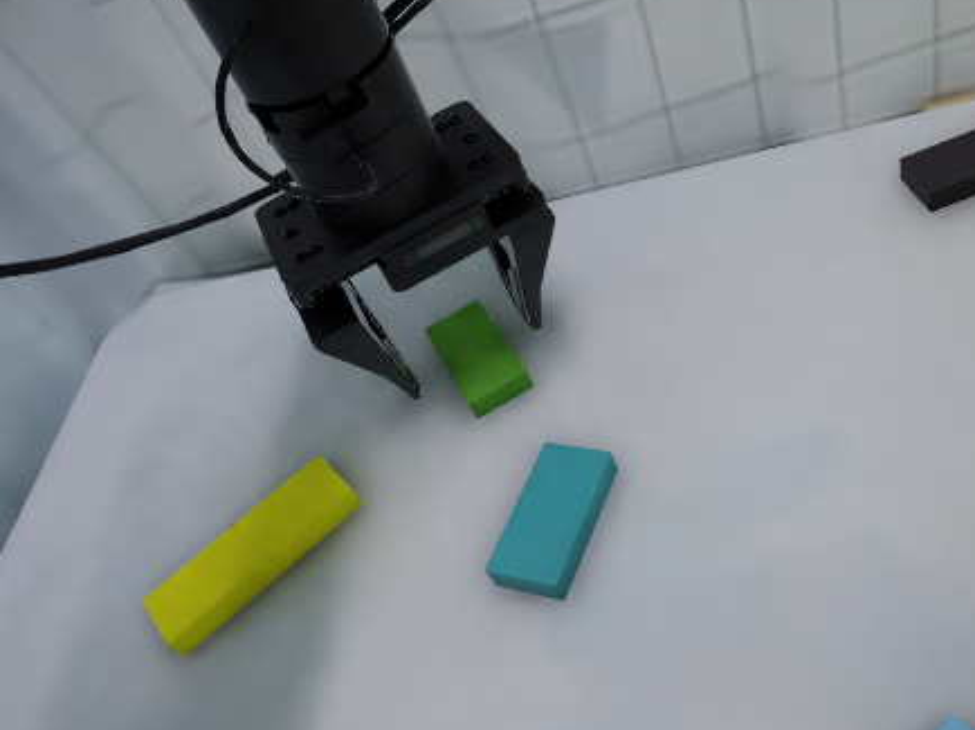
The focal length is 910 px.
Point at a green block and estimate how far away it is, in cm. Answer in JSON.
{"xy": [472, 362], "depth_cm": 42.8}
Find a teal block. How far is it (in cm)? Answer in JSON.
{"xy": [549, 537], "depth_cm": 35.2}
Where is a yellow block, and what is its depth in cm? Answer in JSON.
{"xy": [228, 585], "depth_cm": 38.3}
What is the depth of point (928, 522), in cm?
32.5
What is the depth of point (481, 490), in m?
0.39
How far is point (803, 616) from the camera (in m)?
0.32
